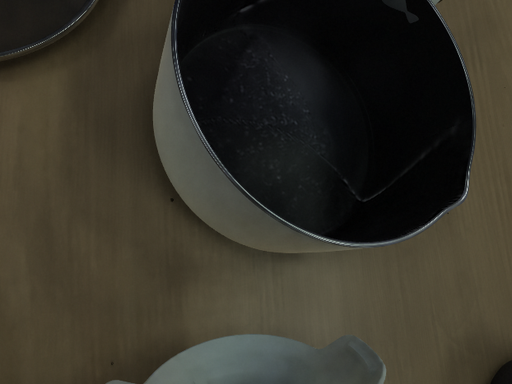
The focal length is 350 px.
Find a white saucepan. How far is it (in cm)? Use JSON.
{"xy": [281, 76], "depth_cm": 24.3}
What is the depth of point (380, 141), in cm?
25.2
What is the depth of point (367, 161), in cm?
25.2
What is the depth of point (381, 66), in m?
0.24
